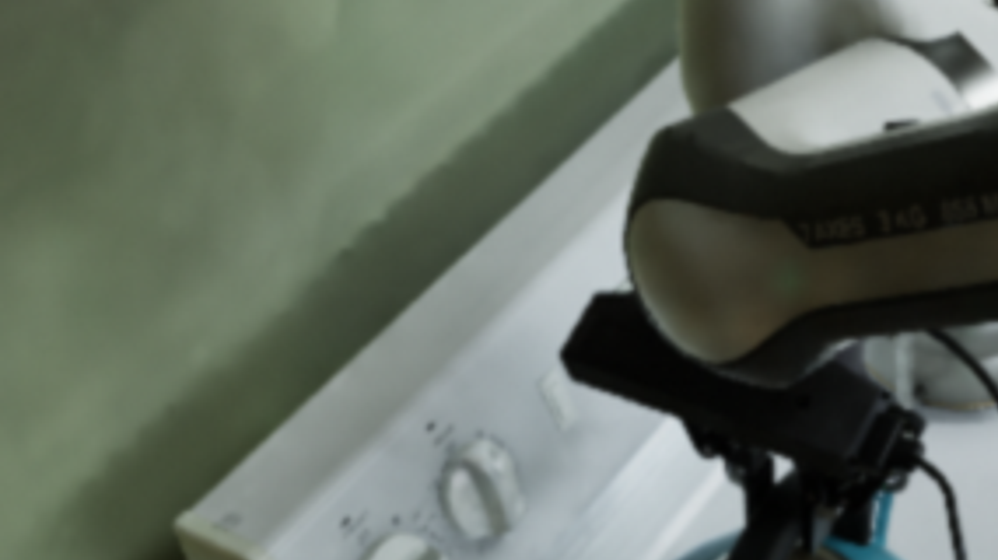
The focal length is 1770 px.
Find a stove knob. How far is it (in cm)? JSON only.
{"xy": [474, 512], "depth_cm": 94.1}
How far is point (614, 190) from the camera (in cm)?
103.2
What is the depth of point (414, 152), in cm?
105.4
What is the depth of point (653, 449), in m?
1.196
